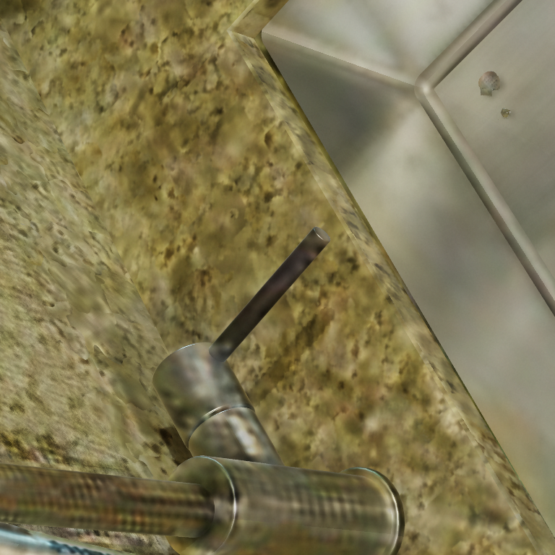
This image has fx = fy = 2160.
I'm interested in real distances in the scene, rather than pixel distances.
**Question:** How distant is pixel [398, 277] from pixel [325, 212]? A rough figure will do. Say it as you would aloud.
**Answer:** Two inches.

**Question:** 100 inches — is pixel [398, 277] closer than that to the camera?
**Answer:** Yes.

**Question:** Is pixel [200, 288] nearer than 90 inches to the camera or not?
**Answer:** Yes.

**Question:** Which is closer to the camera if you compare pixel [523, 183] and pixel [100, 422]?
**Answer:** Pixel [100, 422].

**Question:** Say the depth of pixel [287, 414]. A rough figure will do. Say it as you would aloud.
**Answer:** Forty-one inches.

**Question:** Checking: how far is pixel [200, 288] from pixel [100, 422]? A rough figure will do. Say it as you would aloud.
**Answer:** Four inches.

